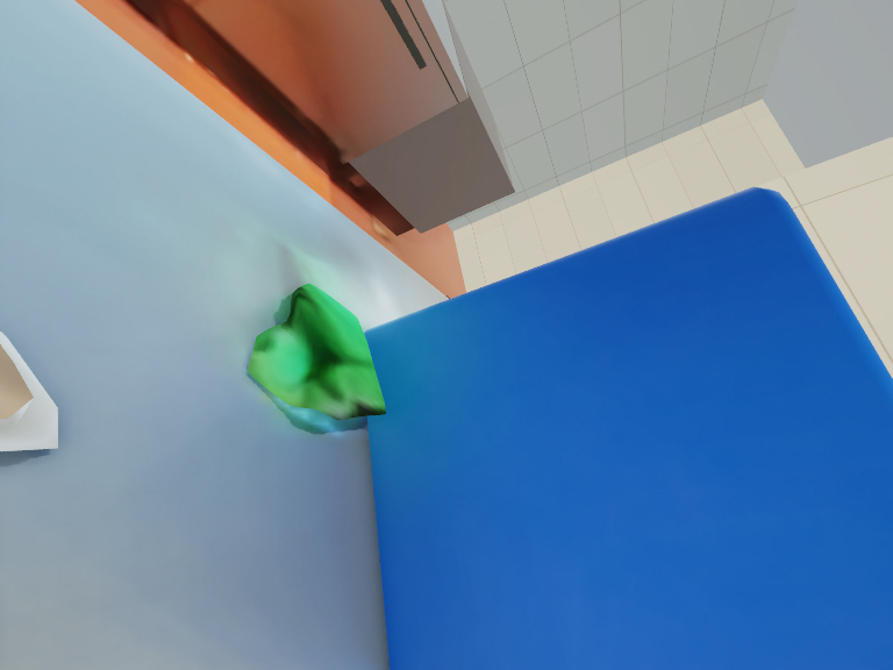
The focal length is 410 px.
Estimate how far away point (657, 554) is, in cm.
26.1
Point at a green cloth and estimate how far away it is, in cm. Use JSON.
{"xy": [321, 357], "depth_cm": 31.6}
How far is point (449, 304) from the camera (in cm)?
38.1
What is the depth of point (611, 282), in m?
0.32
